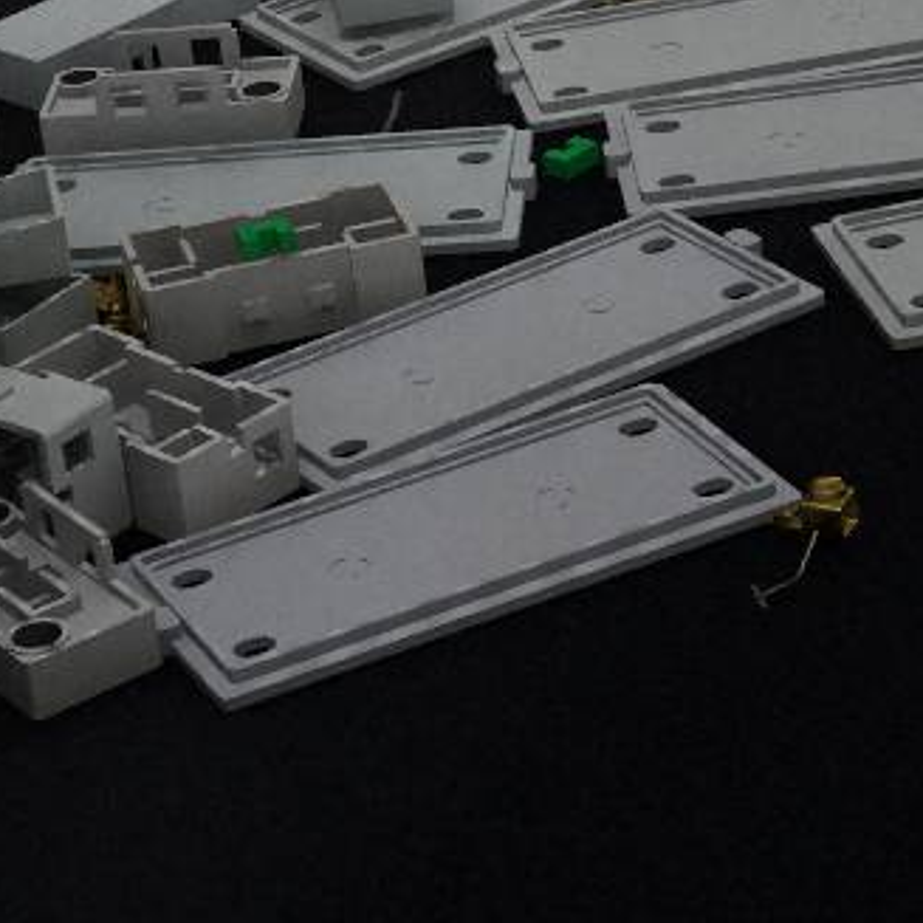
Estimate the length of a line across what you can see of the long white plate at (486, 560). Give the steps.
True size ≈ 7.7 cm
Edges: (158, 641), (738, 443)
Size in pixels = √((738 - 158)² + (641 - 443)²) = 613 px
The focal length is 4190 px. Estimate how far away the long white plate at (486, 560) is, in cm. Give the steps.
Distance from the camera = focal length × true size / size in pixels = 4190 × 7.7 / 613 = 52.6 cm
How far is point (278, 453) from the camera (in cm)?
52.1
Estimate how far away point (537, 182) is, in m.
0.598
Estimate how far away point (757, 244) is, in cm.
56.3
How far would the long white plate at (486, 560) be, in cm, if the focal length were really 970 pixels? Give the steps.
Distance from the camera = focal length × true size / size in pixels = 970 × 7.7 / 613 = 12.2 cm
